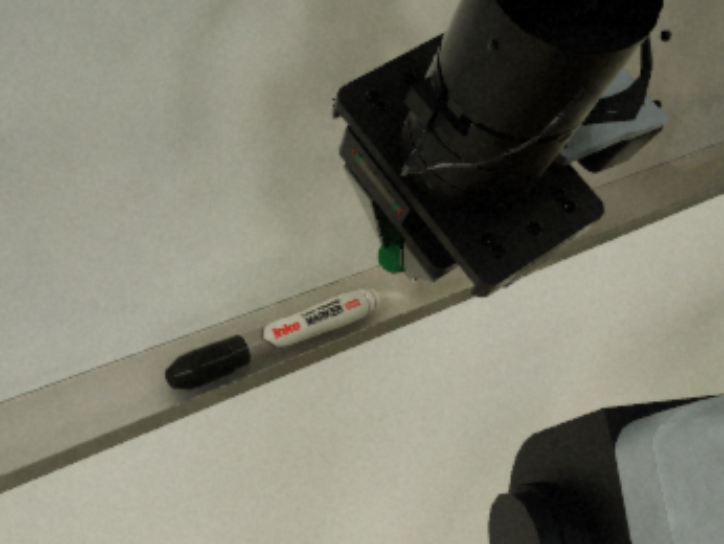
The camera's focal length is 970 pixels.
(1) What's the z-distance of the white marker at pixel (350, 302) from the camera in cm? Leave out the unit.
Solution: 54.0
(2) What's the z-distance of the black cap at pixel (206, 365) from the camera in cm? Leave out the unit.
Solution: 47.7
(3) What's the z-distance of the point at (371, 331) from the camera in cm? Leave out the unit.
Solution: 53.6
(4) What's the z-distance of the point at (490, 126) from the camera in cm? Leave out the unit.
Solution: 32.9
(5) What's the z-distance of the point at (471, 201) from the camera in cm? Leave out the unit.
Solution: 37.3
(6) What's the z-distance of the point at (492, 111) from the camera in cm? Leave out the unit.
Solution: 32.3
